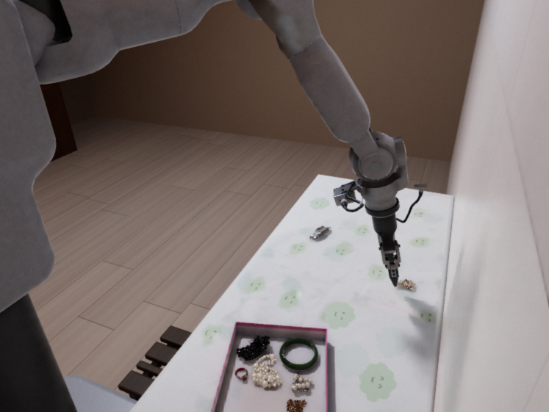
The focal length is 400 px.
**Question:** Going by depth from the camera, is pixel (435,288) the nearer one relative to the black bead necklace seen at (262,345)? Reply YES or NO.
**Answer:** NO

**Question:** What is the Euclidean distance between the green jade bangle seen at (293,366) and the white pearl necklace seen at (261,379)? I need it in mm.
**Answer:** 66

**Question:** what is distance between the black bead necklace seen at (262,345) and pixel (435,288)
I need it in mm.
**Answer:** 448

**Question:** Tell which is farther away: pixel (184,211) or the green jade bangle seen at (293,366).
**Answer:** pixel (184,211)

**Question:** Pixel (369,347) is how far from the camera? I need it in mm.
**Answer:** 818

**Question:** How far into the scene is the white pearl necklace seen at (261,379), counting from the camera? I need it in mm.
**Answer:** 743

